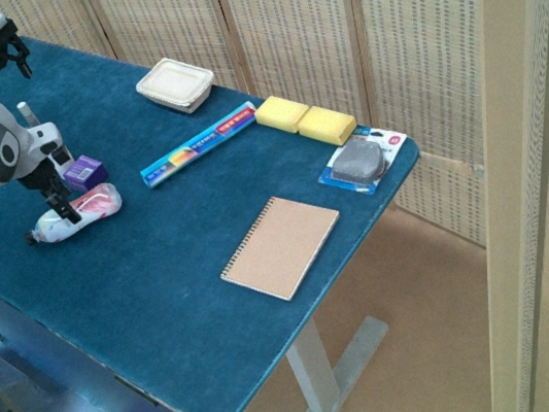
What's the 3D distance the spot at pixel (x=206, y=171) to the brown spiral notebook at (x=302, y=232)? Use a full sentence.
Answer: The Euclidean distance from the spot at pixel (x=206, y=171) to the brown spiral notebook at (x=302, y=232) measures 1.0 feet.
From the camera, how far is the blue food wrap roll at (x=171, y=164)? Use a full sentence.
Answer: Along the camera's viewing axis, the blue food wrap roll at (x=171, y=164) is 5.0 feet out.
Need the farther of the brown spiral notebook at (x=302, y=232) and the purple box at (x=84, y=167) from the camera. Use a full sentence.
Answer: Between the brown spiral notebook at (x=302, y=232) and the purple box at (x=84, y=167), the greater distance from the camera belongs to the purple box.
